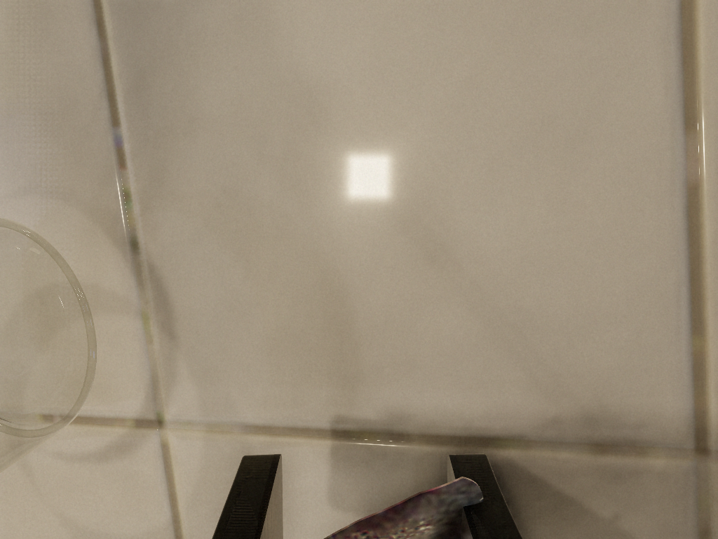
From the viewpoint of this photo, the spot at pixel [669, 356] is 113 millimeters away.
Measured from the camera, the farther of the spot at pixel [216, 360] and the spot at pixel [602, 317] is the spot at pixel [216, 360].
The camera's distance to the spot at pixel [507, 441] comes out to 126 millimeters.
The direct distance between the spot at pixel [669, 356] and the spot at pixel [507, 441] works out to 33 millimeters.
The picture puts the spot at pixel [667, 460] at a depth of 116 millimeters.
